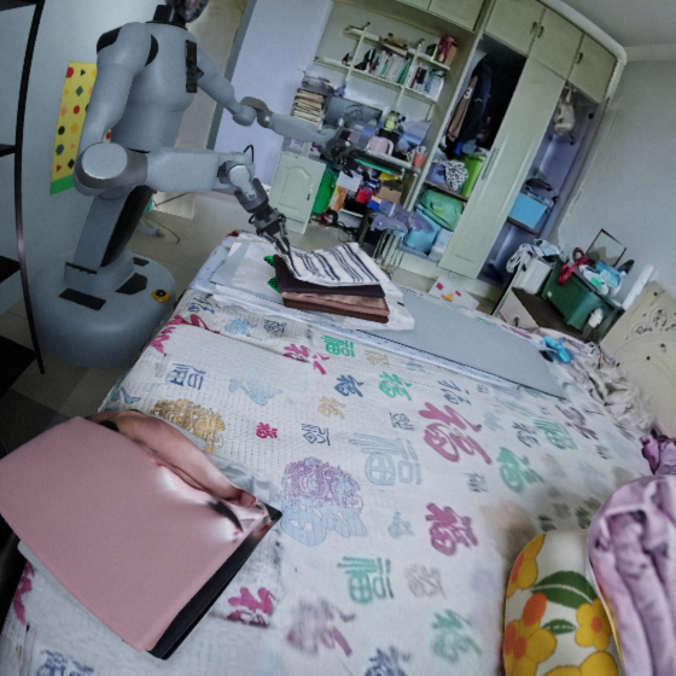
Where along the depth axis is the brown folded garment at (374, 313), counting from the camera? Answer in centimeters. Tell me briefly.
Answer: About 109.0 cm.
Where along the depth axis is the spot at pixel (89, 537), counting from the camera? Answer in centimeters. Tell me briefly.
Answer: About 30.7 cm.
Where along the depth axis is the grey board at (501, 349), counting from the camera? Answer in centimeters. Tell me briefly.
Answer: About 135.1 cm.
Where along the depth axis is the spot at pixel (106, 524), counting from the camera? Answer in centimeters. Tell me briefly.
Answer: About 33.2 cm.
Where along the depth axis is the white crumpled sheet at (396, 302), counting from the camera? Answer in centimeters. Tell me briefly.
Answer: About 132.8 cm.
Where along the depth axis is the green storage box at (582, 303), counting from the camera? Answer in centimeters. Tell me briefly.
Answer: About 175.0 cm.
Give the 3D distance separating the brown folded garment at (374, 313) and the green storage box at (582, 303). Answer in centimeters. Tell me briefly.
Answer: Straight line: 144.1 cm.
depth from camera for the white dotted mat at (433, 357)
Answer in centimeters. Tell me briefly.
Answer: 111.4 cm or so.
